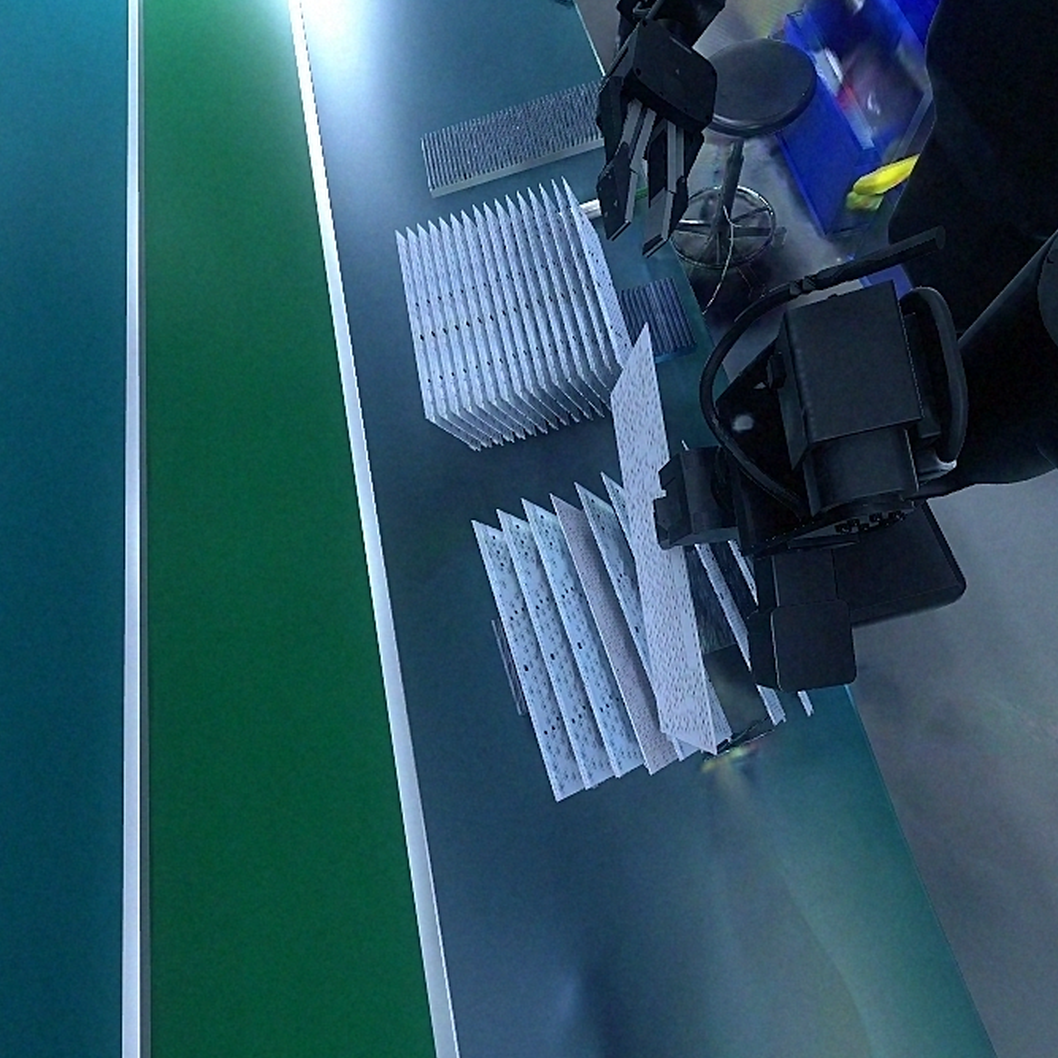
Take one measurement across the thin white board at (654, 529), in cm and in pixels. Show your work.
Actual size ≈ 37.3 cm
Edges: (627, 360), (689, 743)
Size in the image = √((689 - 627)² + (743 - 360)²) = 388 px
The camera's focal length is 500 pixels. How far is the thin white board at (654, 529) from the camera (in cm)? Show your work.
Distance = focal length × actual size / size in the image = 500 × 37.3 / 388 = 48.1 cm
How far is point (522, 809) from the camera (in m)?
0.70
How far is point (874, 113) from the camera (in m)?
1.45
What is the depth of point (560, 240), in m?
0.80
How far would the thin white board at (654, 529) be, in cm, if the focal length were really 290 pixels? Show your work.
Distance = focal length × actual size / size in the image = 290 × 37.3 / 388 = 27.9 cm
